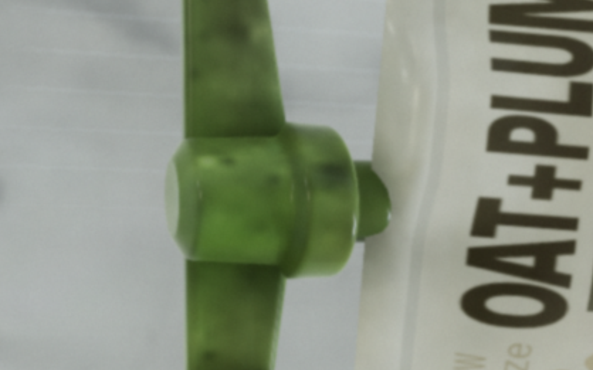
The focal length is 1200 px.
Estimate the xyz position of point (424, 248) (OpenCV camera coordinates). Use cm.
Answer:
(1.4, 0.7, 13.5)

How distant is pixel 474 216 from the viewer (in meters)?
0.134

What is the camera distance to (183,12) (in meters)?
0.132

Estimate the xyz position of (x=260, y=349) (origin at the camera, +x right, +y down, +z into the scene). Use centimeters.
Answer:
(-0.4, 1.8, 13.5)

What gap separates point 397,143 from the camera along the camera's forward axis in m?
0.132

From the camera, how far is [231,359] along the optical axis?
13.5 cm

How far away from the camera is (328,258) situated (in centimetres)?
13.0

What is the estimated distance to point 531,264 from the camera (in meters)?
0.135

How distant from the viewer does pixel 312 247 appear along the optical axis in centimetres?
12.8

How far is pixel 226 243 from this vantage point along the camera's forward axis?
129 mm

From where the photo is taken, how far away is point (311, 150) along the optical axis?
12.8cm

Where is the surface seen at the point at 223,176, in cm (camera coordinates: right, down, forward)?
(-0.8, -0.1, 12.7)
